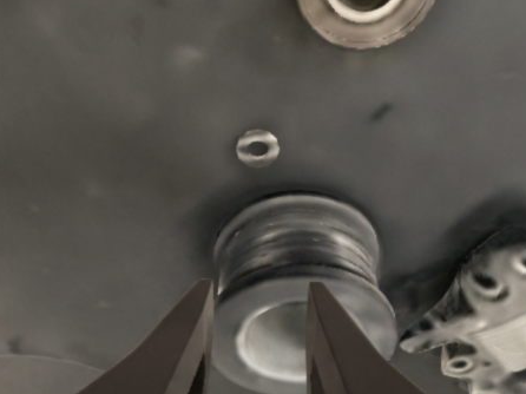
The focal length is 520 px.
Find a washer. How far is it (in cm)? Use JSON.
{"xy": [273, 149], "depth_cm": 15.8}
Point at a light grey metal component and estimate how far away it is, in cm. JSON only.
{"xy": [497, 336], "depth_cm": 17.7}
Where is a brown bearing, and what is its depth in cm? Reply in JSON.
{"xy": [350, 18], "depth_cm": 12.8}
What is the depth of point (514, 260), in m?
0.16
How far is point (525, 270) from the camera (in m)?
0.16
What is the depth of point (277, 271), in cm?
14.1
